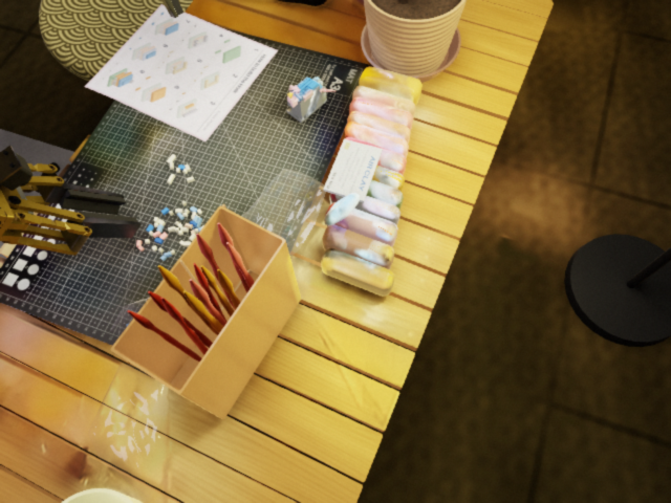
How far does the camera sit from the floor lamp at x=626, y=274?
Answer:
Roughly 841 mm from the viewpoint.
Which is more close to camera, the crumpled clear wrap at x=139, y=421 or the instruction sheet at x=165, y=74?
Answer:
The crumpled clear wrap is closer to the camera.
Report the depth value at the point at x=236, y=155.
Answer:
That's 644 mm.
